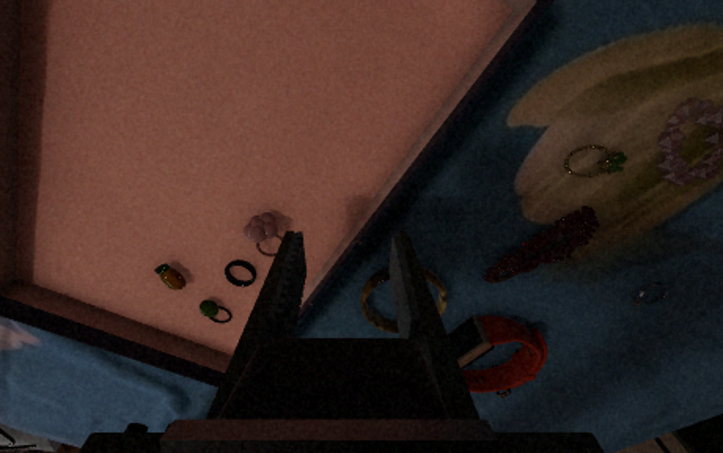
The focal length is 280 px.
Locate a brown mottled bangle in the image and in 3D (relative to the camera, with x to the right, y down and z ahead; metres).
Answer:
(382, 277), at (0.014, 0.034, 0.189)

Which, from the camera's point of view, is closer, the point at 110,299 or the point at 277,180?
the point at 277,180

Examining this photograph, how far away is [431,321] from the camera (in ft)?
0.28

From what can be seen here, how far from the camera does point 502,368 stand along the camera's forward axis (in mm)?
247

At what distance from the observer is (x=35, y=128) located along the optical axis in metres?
0.14

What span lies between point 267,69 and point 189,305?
18.2cm

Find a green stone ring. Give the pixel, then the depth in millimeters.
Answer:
(618, 159), 155 millimeters

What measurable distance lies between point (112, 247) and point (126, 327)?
74mm

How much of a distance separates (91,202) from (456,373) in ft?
0.72

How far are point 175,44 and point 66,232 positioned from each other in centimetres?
14.9

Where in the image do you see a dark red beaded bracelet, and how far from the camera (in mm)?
(506, 265), 192 mm

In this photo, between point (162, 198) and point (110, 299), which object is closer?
point (162, 198)

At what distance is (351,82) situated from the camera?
0.14 metres

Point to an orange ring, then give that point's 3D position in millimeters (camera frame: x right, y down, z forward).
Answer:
(179, 280), at (-126, 37, 189)

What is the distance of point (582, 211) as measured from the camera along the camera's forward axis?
0.578 feet

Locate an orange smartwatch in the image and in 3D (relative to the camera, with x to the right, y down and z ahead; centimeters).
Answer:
[462,343], at (7.6, 8.8, 21.5)

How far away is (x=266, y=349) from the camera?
36mm

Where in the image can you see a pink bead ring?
[261, 225]

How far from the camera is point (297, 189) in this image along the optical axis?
0.540ft

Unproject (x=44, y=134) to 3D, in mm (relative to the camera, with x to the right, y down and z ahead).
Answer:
(-172, -50, 146)

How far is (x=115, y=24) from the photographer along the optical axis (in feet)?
0.40

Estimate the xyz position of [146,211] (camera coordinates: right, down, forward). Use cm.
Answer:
(-13.5, -0.9, 17.1)

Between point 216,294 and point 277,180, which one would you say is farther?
point 216,294
